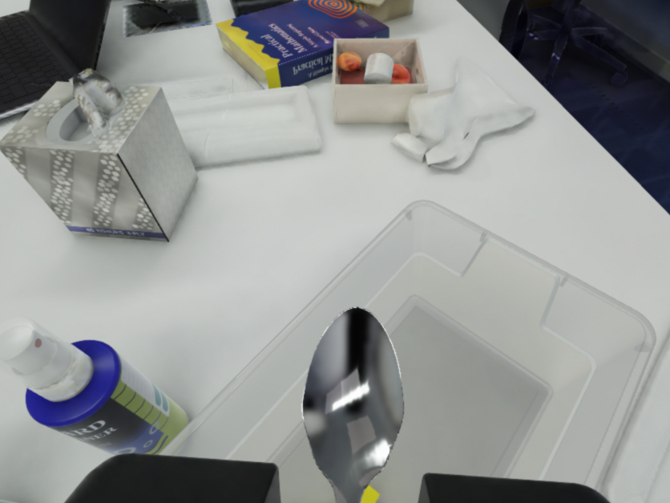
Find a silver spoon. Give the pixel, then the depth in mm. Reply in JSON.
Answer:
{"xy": [371, 418], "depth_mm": 160}

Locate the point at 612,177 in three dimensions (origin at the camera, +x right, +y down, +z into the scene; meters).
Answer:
(0.363, -0.096, 0.515)

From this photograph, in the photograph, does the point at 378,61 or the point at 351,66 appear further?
the point at 351,66

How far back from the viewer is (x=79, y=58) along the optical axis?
0.680 metres

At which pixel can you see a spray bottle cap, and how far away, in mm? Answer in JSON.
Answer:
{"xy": [23, 354], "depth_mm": 195}

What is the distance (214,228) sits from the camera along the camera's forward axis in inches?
19.20

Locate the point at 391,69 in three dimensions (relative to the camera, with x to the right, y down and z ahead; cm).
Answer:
(7.9, -25.1, 55.7)

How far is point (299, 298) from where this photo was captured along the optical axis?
1.399 ft

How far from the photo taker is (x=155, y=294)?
43.6 centimetres

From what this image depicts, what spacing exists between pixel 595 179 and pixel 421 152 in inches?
8.91

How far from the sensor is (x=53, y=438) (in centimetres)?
35.5

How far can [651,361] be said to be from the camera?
37.0cm

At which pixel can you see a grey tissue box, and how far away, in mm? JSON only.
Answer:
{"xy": [91, 166], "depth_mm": 391}

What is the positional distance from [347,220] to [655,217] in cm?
37.0

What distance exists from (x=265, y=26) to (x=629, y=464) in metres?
0.758

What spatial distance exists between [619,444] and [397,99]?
46.2 cm

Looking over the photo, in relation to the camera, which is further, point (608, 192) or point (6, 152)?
point (608, 192)

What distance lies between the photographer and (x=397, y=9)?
78.3 centimetres

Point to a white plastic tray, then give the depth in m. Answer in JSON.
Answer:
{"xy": [212, 126], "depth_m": 0.578}

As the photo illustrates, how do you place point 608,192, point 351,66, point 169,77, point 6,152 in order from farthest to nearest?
point 169,77 > point 351,66 > point 608,192 > point 6,152

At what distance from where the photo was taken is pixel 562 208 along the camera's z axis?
1.596ft
